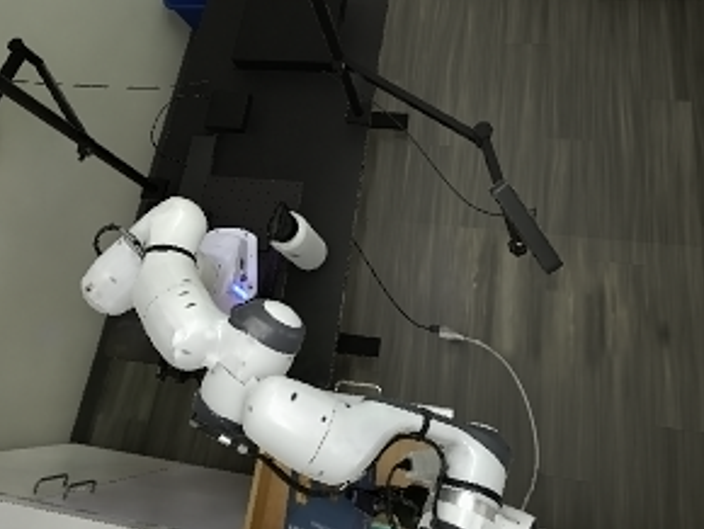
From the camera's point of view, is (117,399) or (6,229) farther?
(117,399)

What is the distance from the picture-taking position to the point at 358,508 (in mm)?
1032

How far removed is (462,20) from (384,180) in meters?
0.840

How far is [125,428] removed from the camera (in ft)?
7.154

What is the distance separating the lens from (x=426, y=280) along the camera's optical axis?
2082 millimetres

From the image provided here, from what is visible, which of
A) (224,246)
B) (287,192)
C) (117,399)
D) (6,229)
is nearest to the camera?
(224,246)

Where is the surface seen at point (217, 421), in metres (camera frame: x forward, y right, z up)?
(0.853, -0.196, -0.223)

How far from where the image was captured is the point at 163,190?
4.932 ft

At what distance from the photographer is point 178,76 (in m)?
2.394

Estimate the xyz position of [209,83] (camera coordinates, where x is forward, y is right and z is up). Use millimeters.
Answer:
(1575, -420, 543)

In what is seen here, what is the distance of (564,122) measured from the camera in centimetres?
211.2

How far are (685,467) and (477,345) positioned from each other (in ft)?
2.402

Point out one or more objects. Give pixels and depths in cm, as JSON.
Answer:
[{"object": "white bottle", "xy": [307, 258], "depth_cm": 128.7}, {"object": "cabinet door", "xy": [222, 493], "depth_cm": 162.4}]

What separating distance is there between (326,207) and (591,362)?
112.8 centimetres

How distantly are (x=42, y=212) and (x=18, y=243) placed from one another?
127 mm

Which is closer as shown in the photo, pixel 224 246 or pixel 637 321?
pixel 224 246

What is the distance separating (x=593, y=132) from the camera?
2080mm

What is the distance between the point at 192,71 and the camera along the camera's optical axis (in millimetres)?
1597
